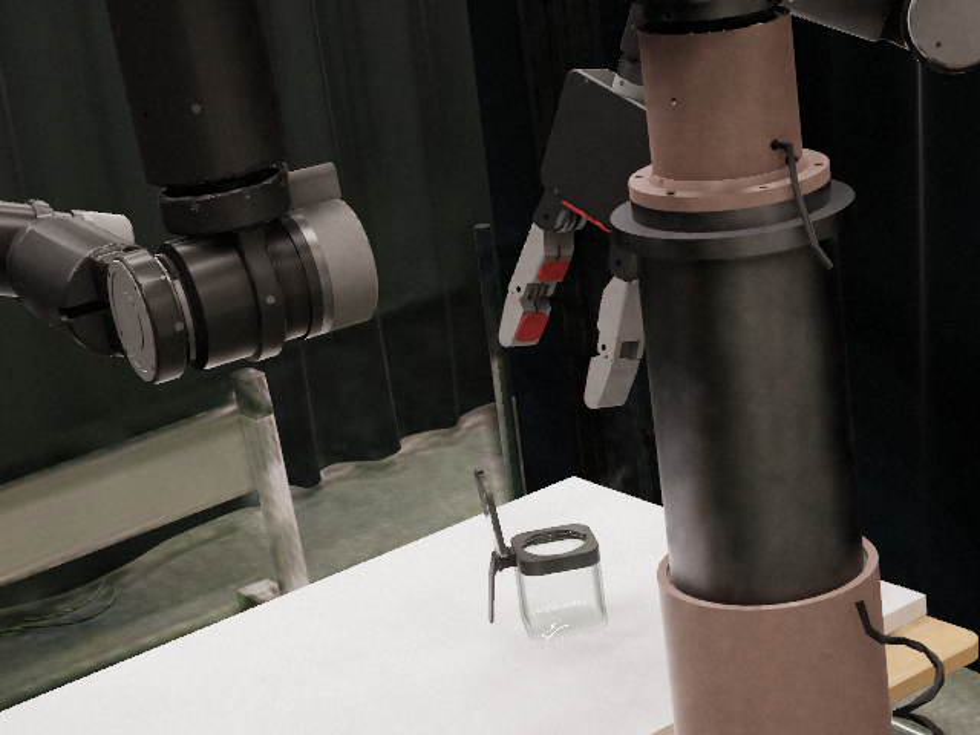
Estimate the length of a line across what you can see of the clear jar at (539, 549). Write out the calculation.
Actual size: about 9.5 cm
Edges: (491, 555), (598, 544)
Apparent size = sqrt((598 - 491)^2 + (555 - 544)^2) = 108 px
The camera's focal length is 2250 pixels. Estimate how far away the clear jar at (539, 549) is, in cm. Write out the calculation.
Depth = focal length * actual size / apparent size = 2250 * 9.5 / 108 = 197.9 cm
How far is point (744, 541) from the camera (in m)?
1.524
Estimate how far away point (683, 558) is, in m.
1.562
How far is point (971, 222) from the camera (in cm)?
311.2
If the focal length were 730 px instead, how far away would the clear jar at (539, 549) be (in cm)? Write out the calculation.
Depth = focal length * actual size / apparent size = 730 * 9.5 / 108 = 64.2 cm
